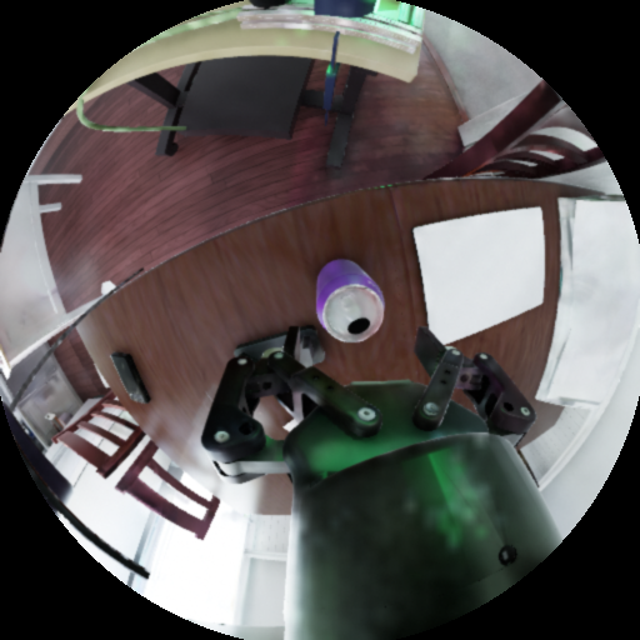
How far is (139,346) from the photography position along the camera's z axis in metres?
0.354

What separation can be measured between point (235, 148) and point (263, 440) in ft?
3.901

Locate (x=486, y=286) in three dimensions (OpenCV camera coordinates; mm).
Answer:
(277, -55, 302)

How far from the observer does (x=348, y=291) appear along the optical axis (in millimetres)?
193

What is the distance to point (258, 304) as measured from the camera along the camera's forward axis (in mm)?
322

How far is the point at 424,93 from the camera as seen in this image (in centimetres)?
65.2

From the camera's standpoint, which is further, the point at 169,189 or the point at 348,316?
the point at 169,189

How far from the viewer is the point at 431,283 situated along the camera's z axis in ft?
0.990

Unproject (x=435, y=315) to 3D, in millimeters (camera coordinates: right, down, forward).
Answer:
(181, -7, 323)

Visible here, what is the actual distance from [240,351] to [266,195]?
0.853 meters

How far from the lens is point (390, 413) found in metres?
0.080

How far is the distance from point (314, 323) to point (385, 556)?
1.039 ft

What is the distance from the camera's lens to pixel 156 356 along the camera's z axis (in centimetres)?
36.3

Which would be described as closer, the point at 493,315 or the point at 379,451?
the point at 379,451

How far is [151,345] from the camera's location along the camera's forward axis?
35.2 centimetres

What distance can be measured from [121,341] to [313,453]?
508 mm

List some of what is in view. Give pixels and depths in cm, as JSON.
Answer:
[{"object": "purple soda can", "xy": [351, 298], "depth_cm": 19.3}, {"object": "chair", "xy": [496, 151], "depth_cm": 16.7}, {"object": "phone", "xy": [130, 383], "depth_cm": 37.3}, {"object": "white folded bag", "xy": [569, 368], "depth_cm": 32.1}, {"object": "white rectangular sheet", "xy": [466, 269], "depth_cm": 29.2}]

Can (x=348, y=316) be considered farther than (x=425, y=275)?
No
